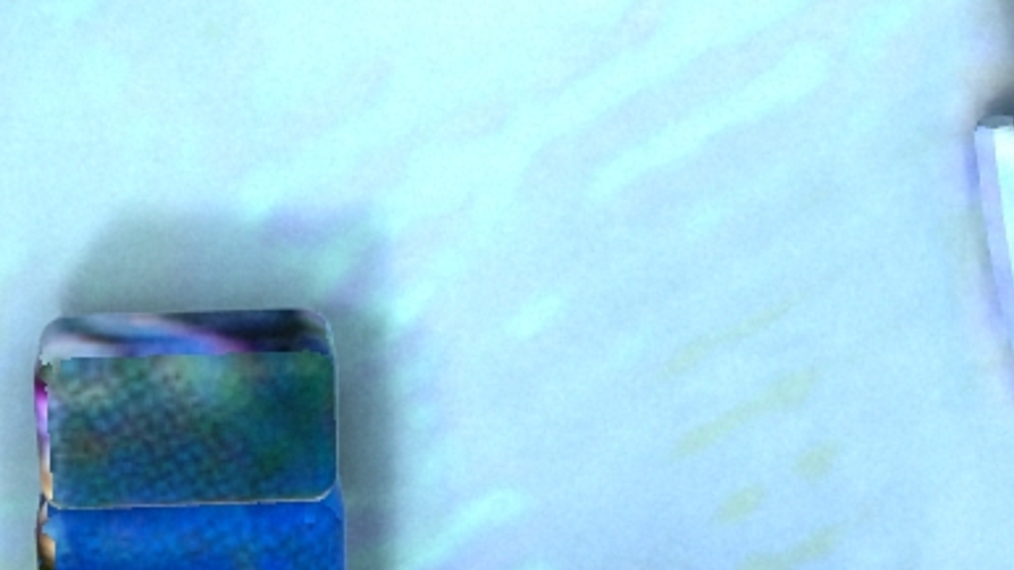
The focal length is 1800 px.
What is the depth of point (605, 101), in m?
0.124
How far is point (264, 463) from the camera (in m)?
0.121
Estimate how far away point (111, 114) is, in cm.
12.3
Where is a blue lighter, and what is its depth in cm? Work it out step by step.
Pixel: (216, 439)
Edge pixels: (36, 538), (346, 533)
Size in the image = √((346 − 36)² + (538 − 533)²) = 310 px
Physical size ≈ 2.1 cm
Distance = focal length × physical size / size in the image = 1800 × 2.1 / 310 = 12.2 cm
